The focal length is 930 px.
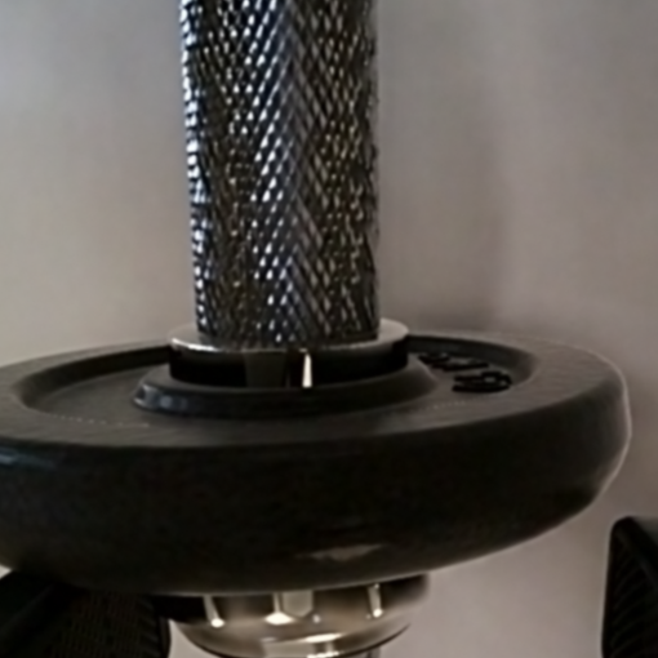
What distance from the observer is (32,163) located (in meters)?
0.21

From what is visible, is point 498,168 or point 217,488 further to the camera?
point 498,168

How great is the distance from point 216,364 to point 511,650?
0.09 m

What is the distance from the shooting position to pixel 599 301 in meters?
0.15

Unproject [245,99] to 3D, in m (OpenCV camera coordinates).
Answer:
(-0.010, -0.027, 0.114)

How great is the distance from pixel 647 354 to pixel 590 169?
0.106ft

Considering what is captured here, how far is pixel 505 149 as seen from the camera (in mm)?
159

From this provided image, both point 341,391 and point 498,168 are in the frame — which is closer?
point 341,391

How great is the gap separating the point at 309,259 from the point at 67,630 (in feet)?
0.17

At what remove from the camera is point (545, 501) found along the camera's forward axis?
3.70 inches

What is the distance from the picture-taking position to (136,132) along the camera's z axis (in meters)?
0.20

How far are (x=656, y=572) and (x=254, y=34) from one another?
7.6 cm

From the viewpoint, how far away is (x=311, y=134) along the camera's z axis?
0.11 metres

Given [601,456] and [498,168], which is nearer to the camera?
[601,456]

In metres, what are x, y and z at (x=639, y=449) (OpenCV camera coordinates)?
(0.054, 0.021, 0.155)

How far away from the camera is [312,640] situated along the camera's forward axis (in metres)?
0.12

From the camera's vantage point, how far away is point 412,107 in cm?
16.6
